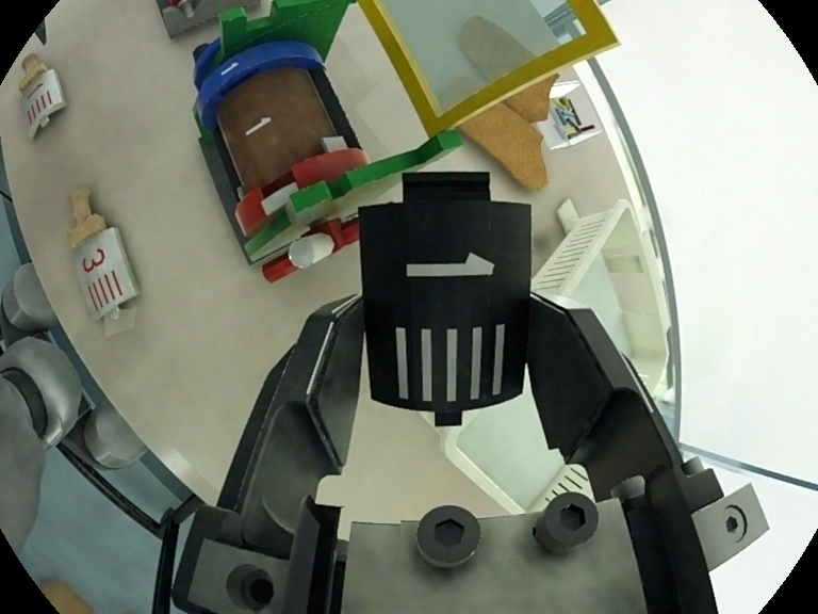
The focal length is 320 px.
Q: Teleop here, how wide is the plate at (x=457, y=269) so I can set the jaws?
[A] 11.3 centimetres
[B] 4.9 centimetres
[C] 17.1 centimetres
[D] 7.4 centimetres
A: B
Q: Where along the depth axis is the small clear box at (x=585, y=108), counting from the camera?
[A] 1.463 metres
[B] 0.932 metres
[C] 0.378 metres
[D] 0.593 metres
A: C
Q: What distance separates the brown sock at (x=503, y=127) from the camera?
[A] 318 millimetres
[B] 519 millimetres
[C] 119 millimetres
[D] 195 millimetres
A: A
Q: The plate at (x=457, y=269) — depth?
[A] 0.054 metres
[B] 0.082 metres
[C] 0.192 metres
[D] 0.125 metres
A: B
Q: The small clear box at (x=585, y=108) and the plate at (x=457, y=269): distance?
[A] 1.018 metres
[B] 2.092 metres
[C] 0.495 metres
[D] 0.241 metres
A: C
